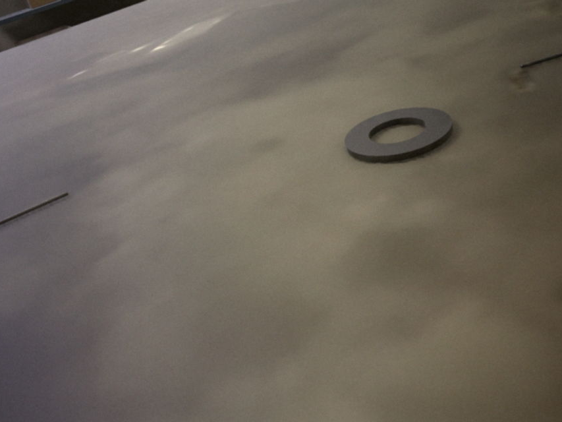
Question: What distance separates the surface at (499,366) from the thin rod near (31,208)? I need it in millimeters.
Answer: Looks like 234 mm.

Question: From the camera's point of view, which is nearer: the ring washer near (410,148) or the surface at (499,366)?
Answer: Going with the surface at (499,366).

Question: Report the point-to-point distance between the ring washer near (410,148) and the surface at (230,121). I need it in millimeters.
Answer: 128 mm

